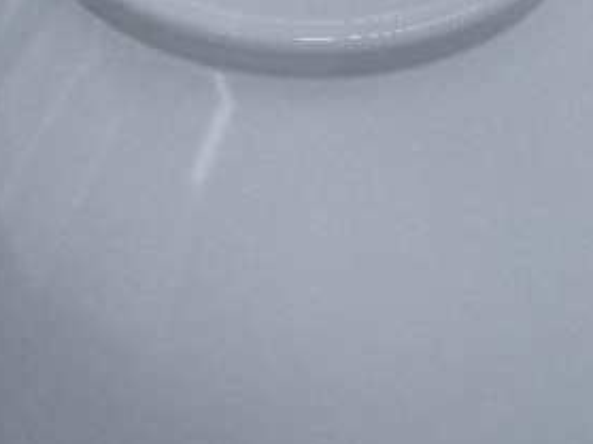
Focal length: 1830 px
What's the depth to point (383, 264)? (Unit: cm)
roughly 19.9 cm
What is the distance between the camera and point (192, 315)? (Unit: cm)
roughly 20.1 cm
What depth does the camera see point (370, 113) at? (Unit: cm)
roughly 19.7 cm
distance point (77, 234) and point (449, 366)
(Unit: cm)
roughly 4.4 cm
